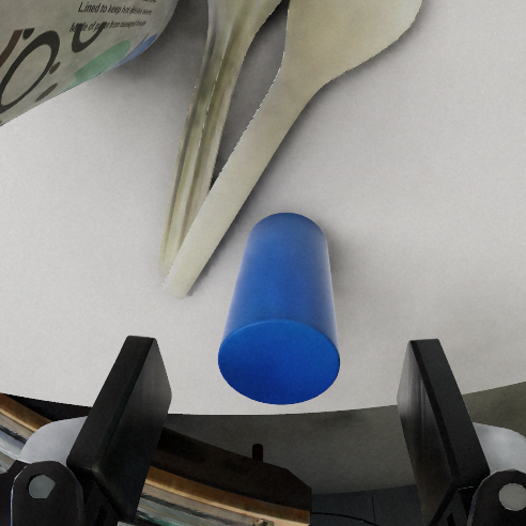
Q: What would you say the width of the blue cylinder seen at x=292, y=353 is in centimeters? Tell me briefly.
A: Maybe 2.7 centimeters.
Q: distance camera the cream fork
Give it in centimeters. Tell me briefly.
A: Close to 11.0 centimeters.
